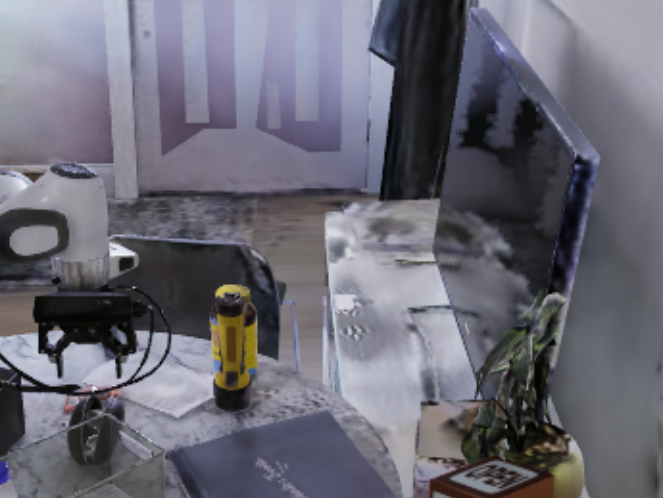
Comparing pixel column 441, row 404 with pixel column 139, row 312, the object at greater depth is pixel column 441, row 404.
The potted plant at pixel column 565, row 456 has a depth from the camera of 177 centimeters.
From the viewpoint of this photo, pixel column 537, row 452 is 178 centimeters away.
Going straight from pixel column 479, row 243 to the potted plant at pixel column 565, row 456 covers 72 centimeters.
